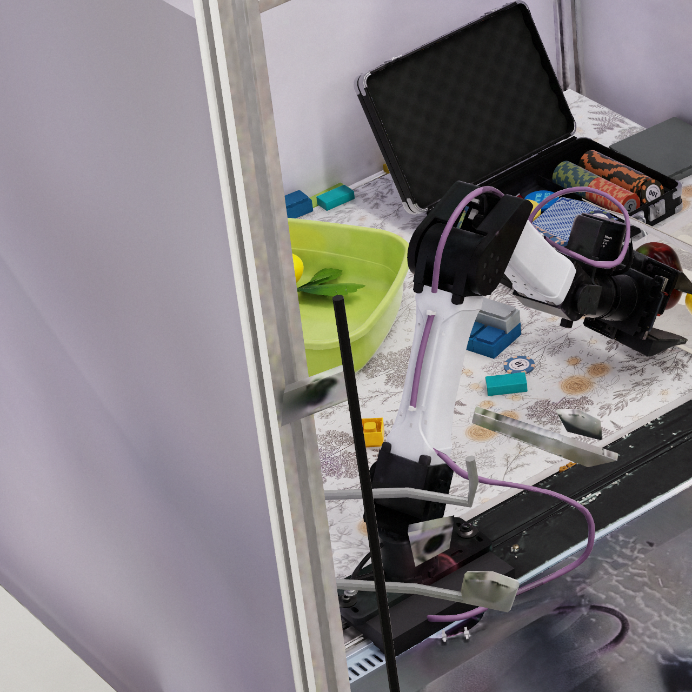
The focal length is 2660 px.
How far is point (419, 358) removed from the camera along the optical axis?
115.38 inches

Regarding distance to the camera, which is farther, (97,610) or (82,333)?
(97,610)

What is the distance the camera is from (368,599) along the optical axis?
2.99 metres

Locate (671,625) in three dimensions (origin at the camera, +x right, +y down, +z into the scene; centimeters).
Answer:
(36.0, 30.9, 294.4)

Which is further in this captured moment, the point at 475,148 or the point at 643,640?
the point at 475,148

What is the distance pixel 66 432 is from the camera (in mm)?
2852

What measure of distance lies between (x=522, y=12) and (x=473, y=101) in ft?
0.51

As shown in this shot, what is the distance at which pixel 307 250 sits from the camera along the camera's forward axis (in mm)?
3599

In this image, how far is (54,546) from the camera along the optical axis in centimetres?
303.1

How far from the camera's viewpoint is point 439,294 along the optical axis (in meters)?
2.92

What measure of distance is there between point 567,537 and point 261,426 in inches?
30.54

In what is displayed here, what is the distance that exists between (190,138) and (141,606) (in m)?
0.74

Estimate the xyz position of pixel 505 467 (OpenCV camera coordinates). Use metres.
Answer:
(0.193, 0.147, 3.219)

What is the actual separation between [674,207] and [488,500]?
2.202ft

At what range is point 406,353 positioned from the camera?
3.44m

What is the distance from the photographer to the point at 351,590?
298.5 cm

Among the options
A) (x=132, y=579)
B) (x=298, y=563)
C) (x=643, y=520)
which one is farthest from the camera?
(x=643, y=520)
